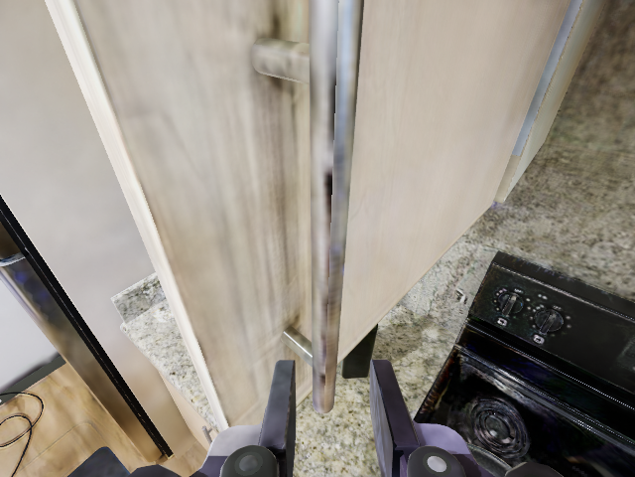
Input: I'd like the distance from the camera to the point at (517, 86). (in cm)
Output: Depth: 29.1 centimeters.
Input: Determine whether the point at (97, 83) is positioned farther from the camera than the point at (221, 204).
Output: No.
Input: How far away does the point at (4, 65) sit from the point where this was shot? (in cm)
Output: It's about 59.8 centimeters away.
